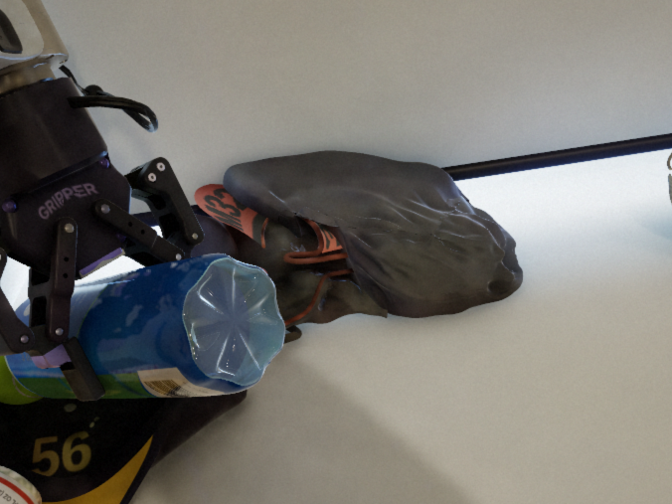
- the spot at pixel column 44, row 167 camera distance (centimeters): 38.0
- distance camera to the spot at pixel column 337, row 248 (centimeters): 61.0
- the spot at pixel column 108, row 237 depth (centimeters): 42.5
